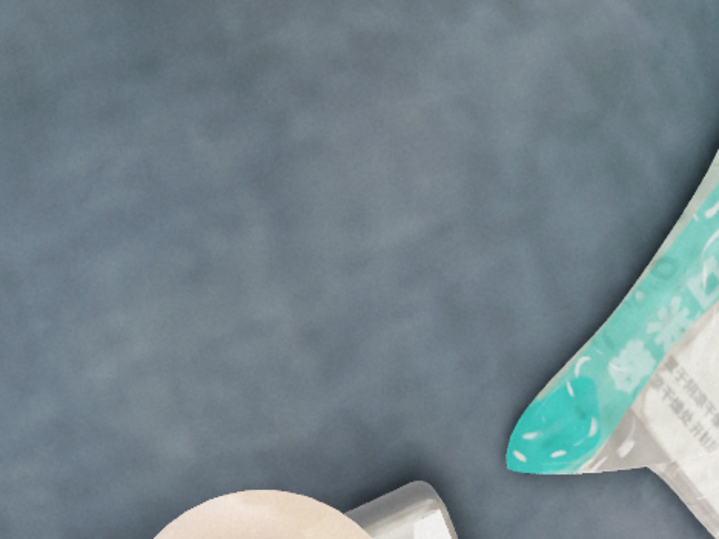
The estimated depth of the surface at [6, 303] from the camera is sixteen centimetres.
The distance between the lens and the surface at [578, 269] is twenty centimetres.
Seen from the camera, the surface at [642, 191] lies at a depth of twenty centimetres.
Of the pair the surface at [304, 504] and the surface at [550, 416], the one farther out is the surface at [550, 416].
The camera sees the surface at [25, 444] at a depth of seventeen centimetres.
